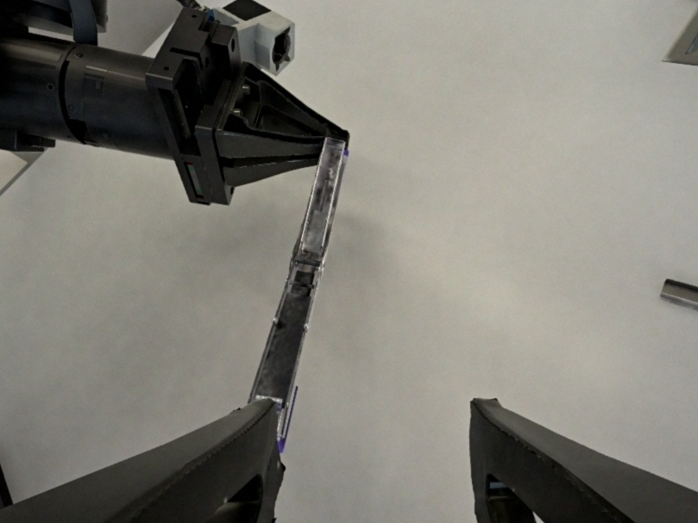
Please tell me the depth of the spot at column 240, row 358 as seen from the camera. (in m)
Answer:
Approximately 0.293 metres.
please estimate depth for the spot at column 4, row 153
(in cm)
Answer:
Approximately 67.8 centimetres.
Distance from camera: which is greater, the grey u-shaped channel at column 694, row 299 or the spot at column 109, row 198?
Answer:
The spot at column 109, row 198.
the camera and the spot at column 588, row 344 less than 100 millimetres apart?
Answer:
No.
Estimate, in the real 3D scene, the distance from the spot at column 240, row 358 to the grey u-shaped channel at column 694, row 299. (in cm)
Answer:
Approximately 28.0 centimetres.
